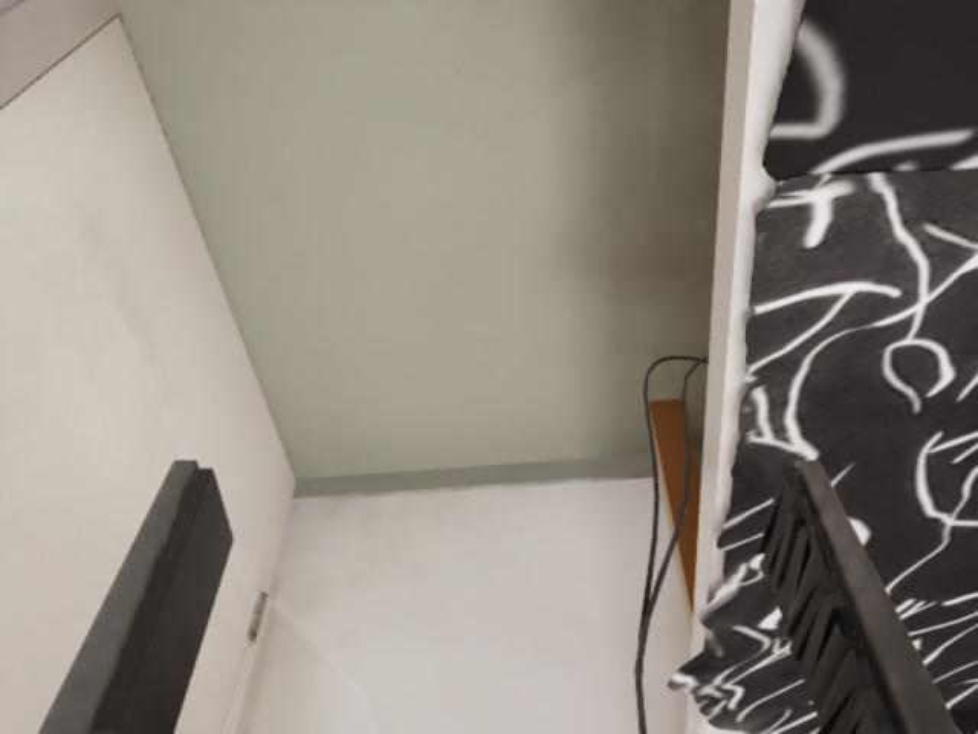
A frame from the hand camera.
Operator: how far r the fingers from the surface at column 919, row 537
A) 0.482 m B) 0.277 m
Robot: B
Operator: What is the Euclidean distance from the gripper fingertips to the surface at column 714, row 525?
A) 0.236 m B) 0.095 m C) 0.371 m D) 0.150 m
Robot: A
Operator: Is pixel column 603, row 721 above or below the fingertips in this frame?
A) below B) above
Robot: A
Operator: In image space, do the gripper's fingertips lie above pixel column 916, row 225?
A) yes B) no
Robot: B
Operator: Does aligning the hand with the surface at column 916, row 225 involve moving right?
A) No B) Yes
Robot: B
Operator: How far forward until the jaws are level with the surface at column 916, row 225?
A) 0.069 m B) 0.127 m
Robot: B
